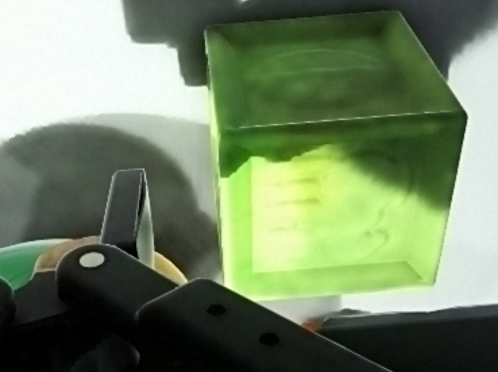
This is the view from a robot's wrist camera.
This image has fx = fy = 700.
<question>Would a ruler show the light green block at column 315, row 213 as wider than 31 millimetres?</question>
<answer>yes</answer>
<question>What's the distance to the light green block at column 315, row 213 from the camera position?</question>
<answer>The light green block at column 315, row 213 sits 167 millimetres from the camera.</answer>
